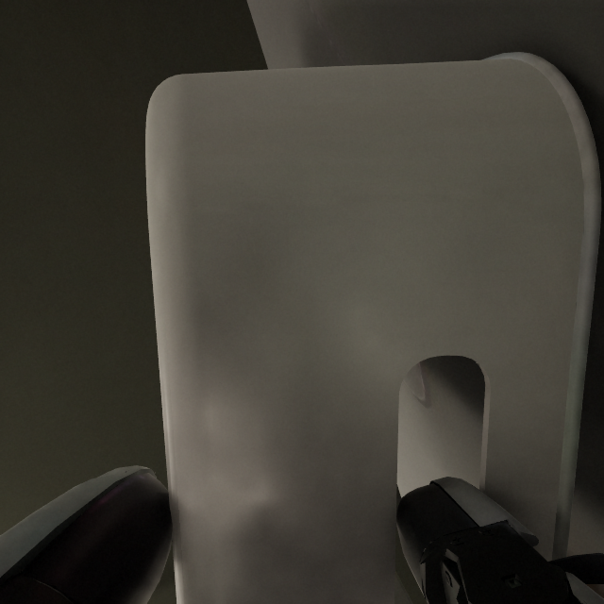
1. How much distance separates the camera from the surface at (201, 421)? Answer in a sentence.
Seen from the camera, the surface at (201, 421) lies at a depth of 109 millimetres.
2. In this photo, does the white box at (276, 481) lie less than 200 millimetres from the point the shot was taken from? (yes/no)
yes
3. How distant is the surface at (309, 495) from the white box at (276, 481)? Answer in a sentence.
The actual distance between the white box at (276, 481) and the surface at (309, 495) is close to 8 millimetres.
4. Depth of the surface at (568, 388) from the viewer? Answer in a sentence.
In this image, the depth of the surface at (568, 388) is roughly 116 millimetres.
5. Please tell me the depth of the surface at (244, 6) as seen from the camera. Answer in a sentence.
The camera depth at the surface at (244, 6) is 931 millimetres.
